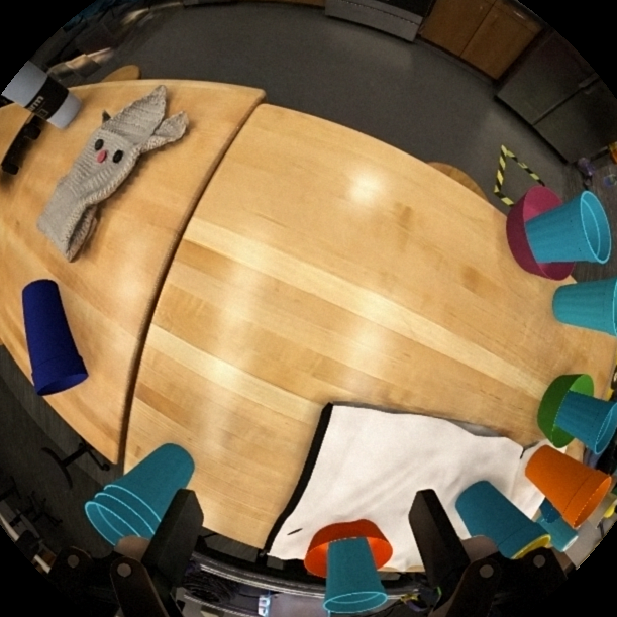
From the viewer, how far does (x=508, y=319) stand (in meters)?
0.256

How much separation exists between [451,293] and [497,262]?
0.082 m

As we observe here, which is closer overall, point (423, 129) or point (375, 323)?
point (375, 323)

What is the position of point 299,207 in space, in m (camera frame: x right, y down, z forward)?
(-0.009, -0.105, 0.255)

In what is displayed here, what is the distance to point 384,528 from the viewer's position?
0.881 feet

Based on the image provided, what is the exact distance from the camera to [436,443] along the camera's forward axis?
25.4 centimetres

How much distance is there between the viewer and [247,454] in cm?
26.8

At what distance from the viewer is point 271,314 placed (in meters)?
0.260

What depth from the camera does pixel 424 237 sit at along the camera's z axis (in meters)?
0.254

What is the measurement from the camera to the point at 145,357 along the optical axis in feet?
0.869

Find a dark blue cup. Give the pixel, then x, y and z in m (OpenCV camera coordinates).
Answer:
[39,297], at (-0.362, -0.016, 0.212)

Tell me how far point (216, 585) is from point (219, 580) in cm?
1.6

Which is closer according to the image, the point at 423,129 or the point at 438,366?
the point at 438,366

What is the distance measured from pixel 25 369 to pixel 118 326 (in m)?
0.326

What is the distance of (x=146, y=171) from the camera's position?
256 millimetres

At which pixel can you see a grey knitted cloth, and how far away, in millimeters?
(74,225), 230 millimeters

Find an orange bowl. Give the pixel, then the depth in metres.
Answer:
[312,556], 0.246 metres

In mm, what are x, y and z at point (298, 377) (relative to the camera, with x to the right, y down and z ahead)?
(-10, 72, 262)

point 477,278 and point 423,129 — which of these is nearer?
point 477,278

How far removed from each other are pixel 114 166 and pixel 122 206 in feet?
0.209
